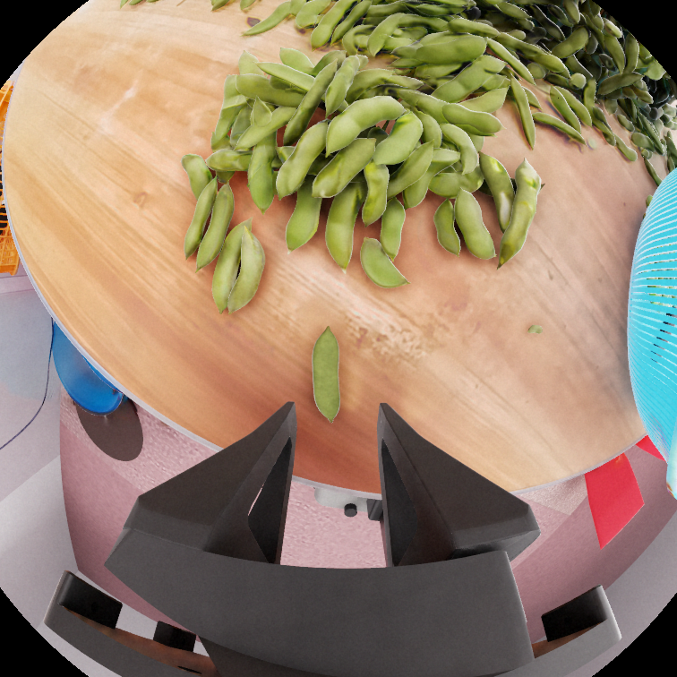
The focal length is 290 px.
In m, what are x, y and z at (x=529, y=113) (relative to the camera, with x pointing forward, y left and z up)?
(0.108, -0.113, 0.133)

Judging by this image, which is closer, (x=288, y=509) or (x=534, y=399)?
(x=534, y=399)

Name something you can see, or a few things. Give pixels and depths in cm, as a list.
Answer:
- long pod [525,171]: 10.6 cm
- green pod [323,381]: 14.1 cm

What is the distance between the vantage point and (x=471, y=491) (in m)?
0.049

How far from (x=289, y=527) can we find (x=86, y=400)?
3.287ft

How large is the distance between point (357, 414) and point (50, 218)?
264 mm

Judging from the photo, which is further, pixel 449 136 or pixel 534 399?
pixel 534 399

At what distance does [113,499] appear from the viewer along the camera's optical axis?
109.7cm

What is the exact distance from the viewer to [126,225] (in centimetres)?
13.2

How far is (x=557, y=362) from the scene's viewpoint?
0.483 feet

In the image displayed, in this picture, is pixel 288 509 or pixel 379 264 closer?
pixel 379 264

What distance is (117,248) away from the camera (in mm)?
135

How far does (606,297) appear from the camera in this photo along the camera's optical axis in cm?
13.8

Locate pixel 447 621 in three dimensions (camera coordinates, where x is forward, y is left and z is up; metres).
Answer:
(0.025, -0.015, -0.040)

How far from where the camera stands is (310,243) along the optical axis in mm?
136

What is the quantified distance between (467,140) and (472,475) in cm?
13.5

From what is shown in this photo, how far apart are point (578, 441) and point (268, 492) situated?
0.733 feet

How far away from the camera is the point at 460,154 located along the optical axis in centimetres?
10.3
